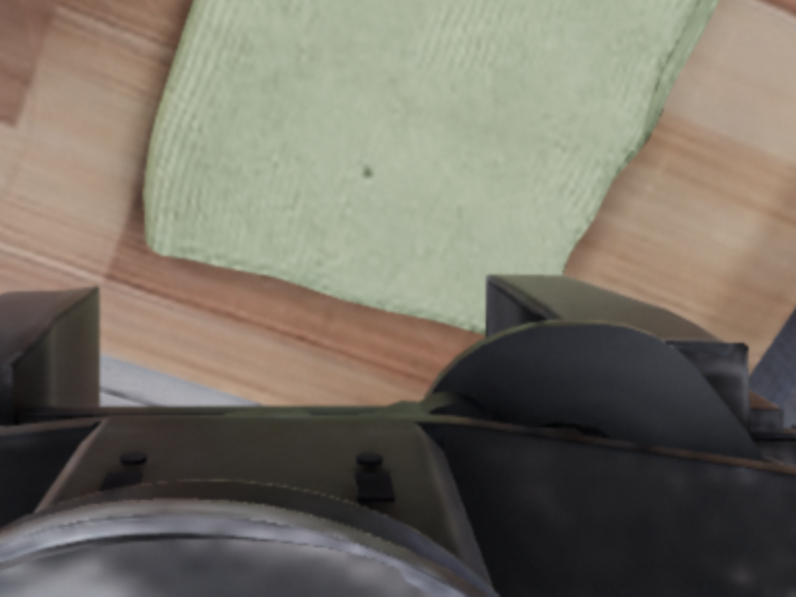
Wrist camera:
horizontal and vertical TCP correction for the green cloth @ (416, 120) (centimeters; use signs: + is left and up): -2.5, +3.0
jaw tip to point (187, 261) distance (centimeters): 11.7
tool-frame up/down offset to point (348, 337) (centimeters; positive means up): -2.4
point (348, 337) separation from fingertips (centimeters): 12.6
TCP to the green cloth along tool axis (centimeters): 9.5
